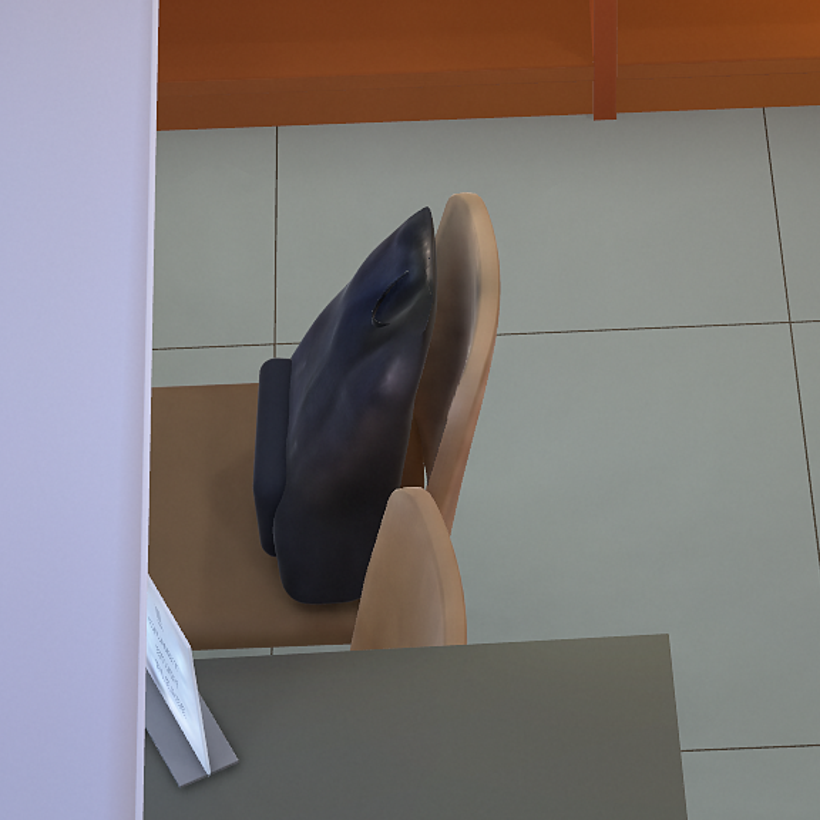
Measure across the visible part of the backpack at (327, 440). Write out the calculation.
True span ~ 44.1 cm
Edges: (294, 599), (366, 257)
Span in the image = sqrt((366 - 294)**2 + (599 - 257)**2) = 349 px
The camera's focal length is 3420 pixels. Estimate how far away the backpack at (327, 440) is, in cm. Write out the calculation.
Depth = focal length * true span / span in the image = 3420 * 44.1 / 349 = 432.2 cm
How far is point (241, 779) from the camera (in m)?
3.343
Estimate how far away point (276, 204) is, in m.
5.503
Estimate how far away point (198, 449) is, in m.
4.539
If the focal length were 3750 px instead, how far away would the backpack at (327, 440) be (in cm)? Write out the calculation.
Depth = focal length * true span / span in the image = 3750 * 44.1 / 349 = 473.9 cm
